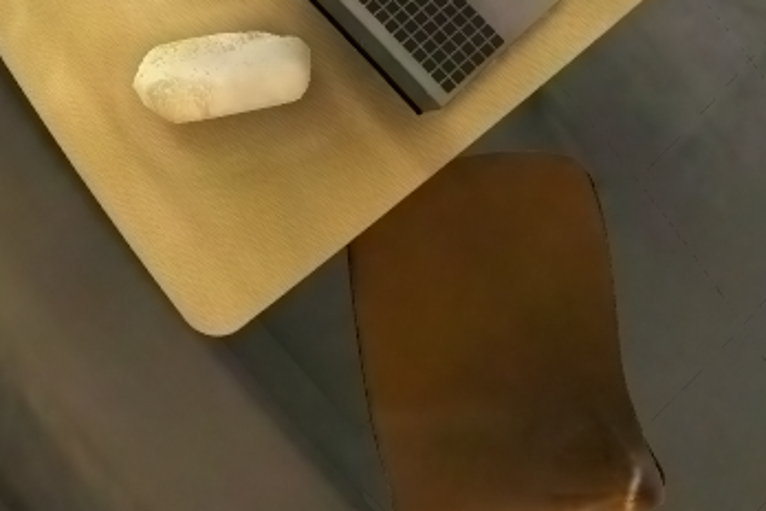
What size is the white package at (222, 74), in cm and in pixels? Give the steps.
Actual size ~ 20.9 cm
Endpoints: (134, 89), (309, 60)
Apparent size = sqrt((309 - 134)**2 + (89 - 60)**2) = 177 px
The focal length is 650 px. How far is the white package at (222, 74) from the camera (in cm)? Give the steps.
Distance from the camera = focal length * actual size / apparent size = 650 * 20.9 / 177 = 76.8 cm
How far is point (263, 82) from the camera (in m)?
0.726
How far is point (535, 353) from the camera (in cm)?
104.0
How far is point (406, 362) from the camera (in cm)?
104.8
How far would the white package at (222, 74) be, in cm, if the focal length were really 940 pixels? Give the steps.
Distance from the camera = focal length * actual size / apparent size = 940 * 20.9 / 177 = 111.0 cm
